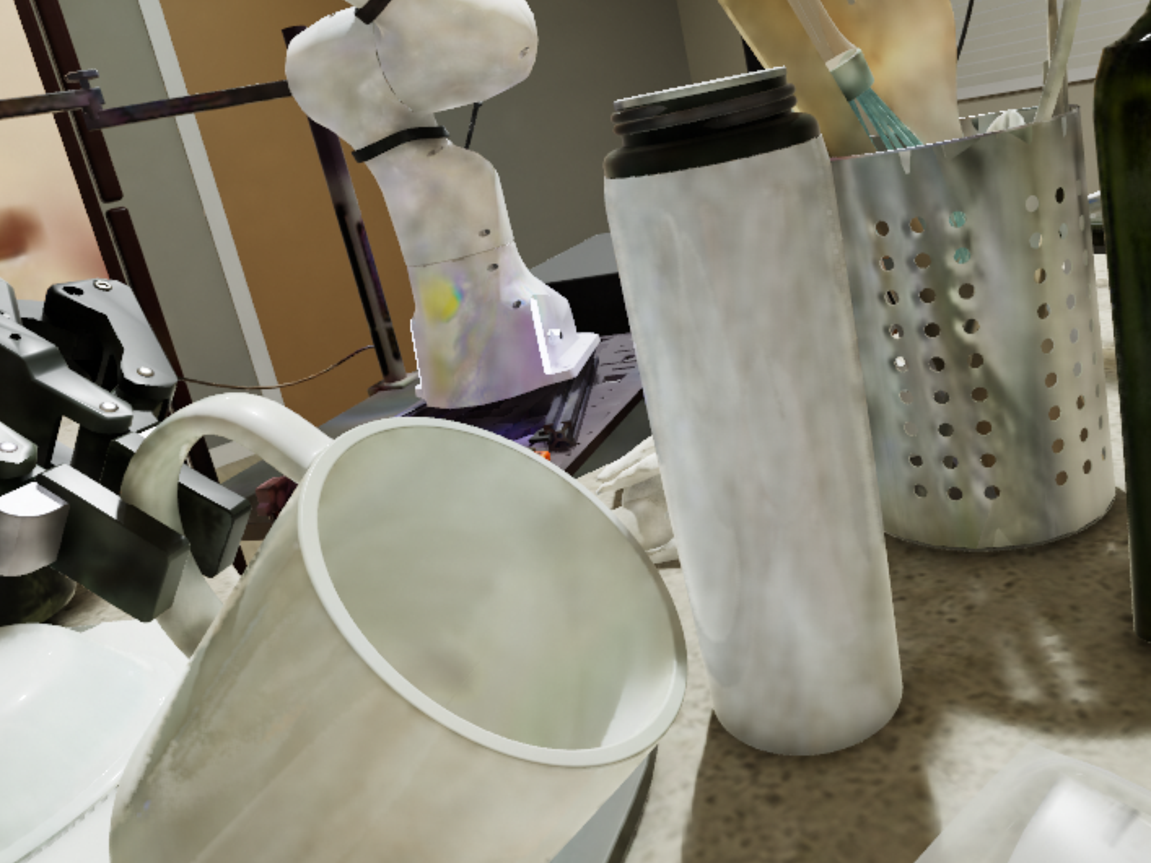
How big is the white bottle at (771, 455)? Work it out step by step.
Real size ≈ 21.8 cm
Opposite edges: (697, 83), (831, 752)
Size in pixels = √((831 − 697)² + (752 − 83)²) = 682 px
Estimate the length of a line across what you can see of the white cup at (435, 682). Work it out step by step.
Real size ≈ 10.4 cm
Opposite edges: (180, 675), (685, 690)
Size in pixels = √((685 − 180)² + (690 − 675)²) = 505 px
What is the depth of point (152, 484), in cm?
20.8
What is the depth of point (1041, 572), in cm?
38.0
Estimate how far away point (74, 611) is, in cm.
54.9
